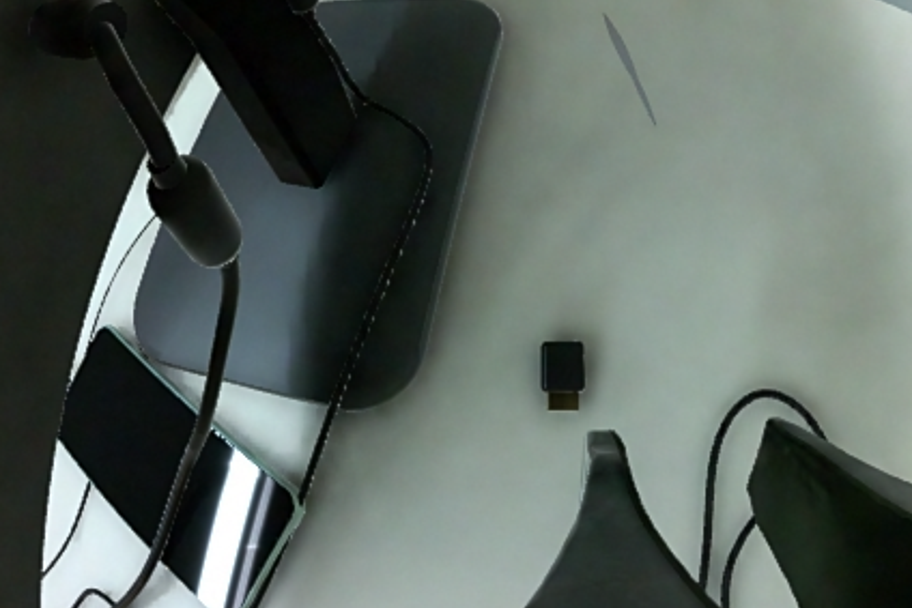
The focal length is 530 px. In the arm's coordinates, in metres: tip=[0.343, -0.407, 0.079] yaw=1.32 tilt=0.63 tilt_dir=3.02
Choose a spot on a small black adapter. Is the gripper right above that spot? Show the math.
Small black adapter: at (568, 355)
Spot straight below the gripper: (632, 461)
Gap right in the picture ~ -0.024 m
Gap up in the picture ~ 0.041 m
Picture right, in the arm's axes = (cos(yaw), sin(yaw)) = (cos(1.32), sin(1.32)) = (0.248, 0.969)
Picture up, in the arm's axes = (-sin(yaw), cos(yaw)) = (-0.969, 0.248)
Move = gap right * picture right + gap up * picture up = -0.024 * (0.248, 0.969) + 0.041 * (-0.969, 0.248) = (-0.046, -0.013) m
Target = tip + move = (0.343, -0.407) + (-0.046, -0.013) = (0.297, -0.420) m
Distance to move = sqrt((-0.046)**2 + (-0.013)**2) = 0.048 m
Lined up (within 0.02 m)? 0.048 >= 0.02, so no
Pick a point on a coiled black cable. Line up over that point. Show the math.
Coiled black cable: at (809, 420)
Spot straight below the gripper: (632, 461)
Gap right in the picture ~ 0.076 m
Gap up in the picture ~ 0.011 m
Picture right, in the arm's axes = (cos(yaw), sin(yaw)) = (cos(1.32), sin(1.32)) = (0.248, 0.969)
Picture up, in the arm's axes = (-sin(yaw), cos(yaw)) = (-0.969, 0.248)
Move = gap right * picture right + gap up * picture up = 0.076 * (0.248, 0.969) + 0.011 * (-0.969, 0.248) = (0.008, 0.076) m
Target = tip + move = (0.343, -0.407) + (0.008, 0.076) = (0.351, -0.331) m
Distance to move = sqrt(0.008**2 + 0.076**2) = 0.076 m
Lined up before moving (within 0.02 m)? 0.076 >= 0.02, so no
